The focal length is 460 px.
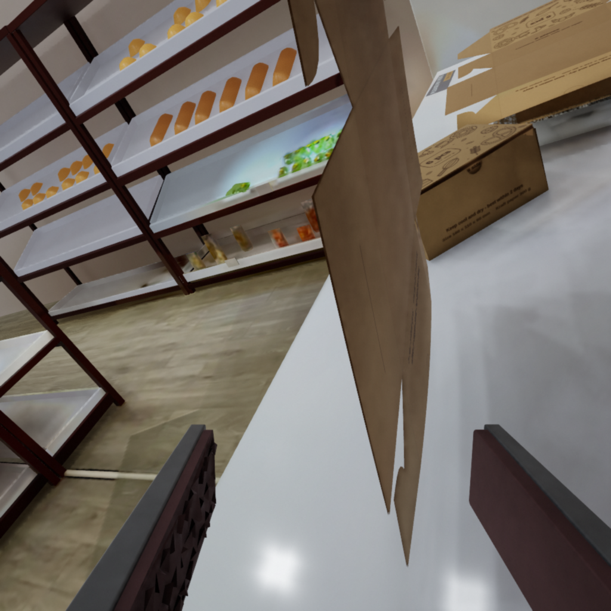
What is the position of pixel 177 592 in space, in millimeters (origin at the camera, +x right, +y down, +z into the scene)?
(-22, 49, 78)

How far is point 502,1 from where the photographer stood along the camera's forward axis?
1.213 m

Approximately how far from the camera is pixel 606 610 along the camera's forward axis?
6.1 cm

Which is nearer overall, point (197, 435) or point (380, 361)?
point (197, 435)

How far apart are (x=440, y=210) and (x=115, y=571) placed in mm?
487

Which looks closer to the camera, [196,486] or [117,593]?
[117,593]

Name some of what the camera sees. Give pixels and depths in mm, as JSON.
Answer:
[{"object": "unfolded cardboard box", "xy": [373, 278], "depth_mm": 169}]

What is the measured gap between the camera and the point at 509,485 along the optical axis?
0.089 meters

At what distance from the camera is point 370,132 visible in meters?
0.185

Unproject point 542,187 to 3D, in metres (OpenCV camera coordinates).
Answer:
(0.270, -0.135, 0.526)

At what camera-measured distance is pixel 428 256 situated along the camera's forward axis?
0.517 metres

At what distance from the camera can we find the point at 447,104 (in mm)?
705

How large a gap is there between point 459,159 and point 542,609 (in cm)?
49.6

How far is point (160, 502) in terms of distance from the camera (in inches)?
3.10

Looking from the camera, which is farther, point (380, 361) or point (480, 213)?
point (480, 213)

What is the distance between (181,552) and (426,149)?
0.597 metres

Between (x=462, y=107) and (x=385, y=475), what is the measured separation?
640 millimetres

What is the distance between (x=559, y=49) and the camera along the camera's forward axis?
65.7 centimetres
